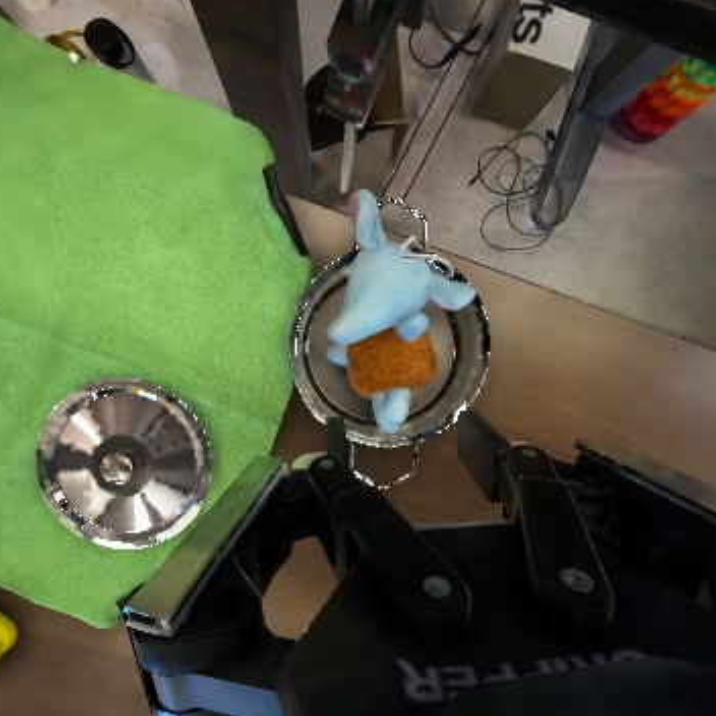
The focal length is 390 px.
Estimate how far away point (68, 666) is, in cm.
23.7
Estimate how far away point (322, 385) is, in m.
0.224
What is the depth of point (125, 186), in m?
0.214
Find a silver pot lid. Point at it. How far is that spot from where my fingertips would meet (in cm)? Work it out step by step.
Where the fingertips would meet: pixel (399, 431), depth ~ 17.2 cm
Silver pot lid: pixel (135, 479), depth ~ 22.0 cm
Ahead = object depth - fingertip depth = 22.0 - 17.2 = 4.8 cm
Right of the fingertips ~ -13.8 cm
Down from the fingertips ~ 3.3 cm
Straight-line distance = sqrt(ahead**2 + right**2 + down**2) = sqrt(4.8**2 + (-13.8)**2 + 3.3**2) = 15.0 cm
